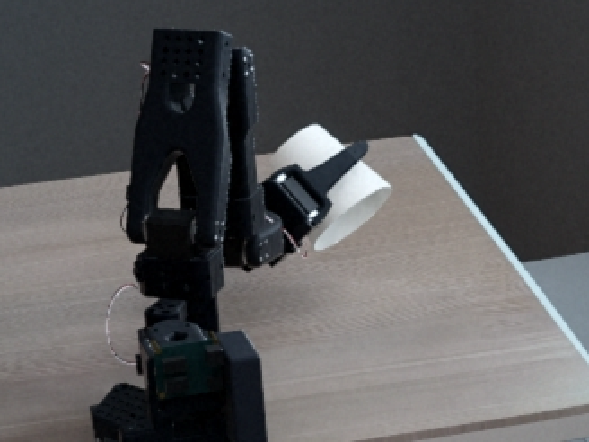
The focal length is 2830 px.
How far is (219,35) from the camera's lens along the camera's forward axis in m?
1.844

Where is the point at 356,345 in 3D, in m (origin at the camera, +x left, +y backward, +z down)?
(-0.043, -1.985, 0.088)

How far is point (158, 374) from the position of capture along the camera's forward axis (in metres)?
1.773

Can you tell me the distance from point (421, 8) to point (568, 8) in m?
0.449

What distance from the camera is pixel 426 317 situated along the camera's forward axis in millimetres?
2026

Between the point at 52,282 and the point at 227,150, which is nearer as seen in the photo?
the point at 227,150

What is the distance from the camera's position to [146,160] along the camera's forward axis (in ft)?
6.081

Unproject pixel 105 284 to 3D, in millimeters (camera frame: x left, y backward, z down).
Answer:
(142, -2134, 48)

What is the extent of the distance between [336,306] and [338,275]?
0.062 m

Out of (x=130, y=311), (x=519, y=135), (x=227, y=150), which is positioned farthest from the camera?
(x=519, y=135)

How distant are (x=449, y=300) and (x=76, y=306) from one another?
277 millimetres

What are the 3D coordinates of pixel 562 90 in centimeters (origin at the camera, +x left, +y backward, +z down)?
(-35.0, -368.0, -17.0)

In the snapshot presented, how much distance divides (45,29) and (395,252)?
1.816 metres

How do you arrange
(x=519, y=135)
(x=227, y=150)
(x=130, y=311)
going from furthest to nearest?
(x=519, y=135), (x=130, y=311), (x=227, y=150)

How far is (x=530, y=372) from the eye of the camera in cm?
191.7

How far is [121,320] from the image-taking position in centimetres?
206.3

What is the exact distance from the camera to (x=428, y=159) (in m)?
2.360

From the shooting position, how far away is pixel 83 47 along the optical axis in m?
3.919

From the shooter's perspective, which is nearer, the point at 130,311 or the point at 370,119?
the point at 130,311

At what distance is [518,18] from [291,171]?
1.860 metres

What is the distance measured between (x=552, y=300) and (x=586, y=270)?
0.081 metres

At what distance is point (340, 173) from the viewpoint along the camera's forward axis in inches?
79.55
